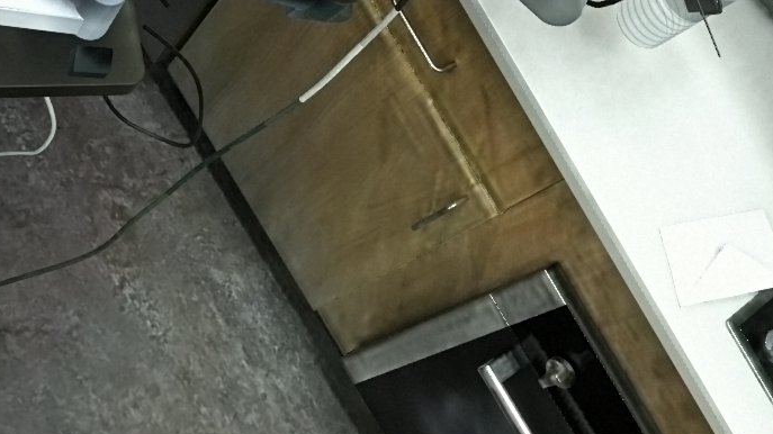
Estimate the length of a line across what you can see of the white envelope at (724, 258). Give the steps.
Real size ≈ 9.2 cm
Edge pixels: (715, 217), (733, 296)
Size in pixels = √((733 - 715)² + (296 - 217)²) = 81 px
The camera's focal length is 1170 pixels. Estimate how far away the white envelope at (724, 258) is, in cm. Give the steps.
Depth = focal length · real size / size in pixels = 1170 · 9.2 / 81 = 132.9 cm
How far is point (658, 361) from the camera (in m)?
1.323
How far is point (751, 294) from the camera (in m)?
1.325
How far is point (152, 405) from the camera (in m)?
1.814
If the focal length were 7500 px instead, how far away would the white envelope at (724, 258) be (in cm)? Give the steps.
Depth = focal length · real size / size in pixels = 7500 · 9.2 / 81 = 851.9 cm
